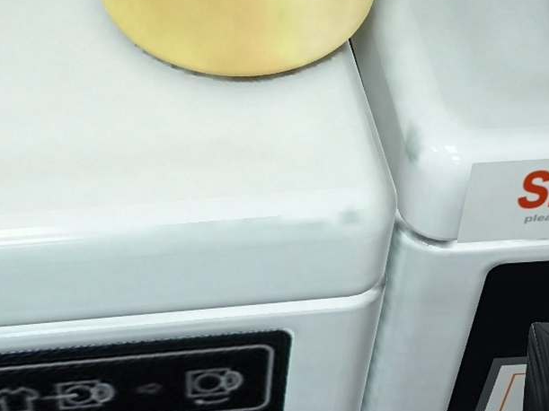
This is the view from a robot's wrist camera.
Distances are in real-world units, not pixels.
straight-line distance point column 501, row 350 to point column 482, row 239: 6.1 centimeters.
point column 501, row 350 or point column 196, row 23 farther away: Point column 501, row 350.
front-most of point column 541, row 308, point column 170, row 7: Point column 170, row 7.
point column 482, row 239 observed depth: 31.1 centimeters.
point column 253, row 72 depth from viewpoint: 29.2 centimeters.
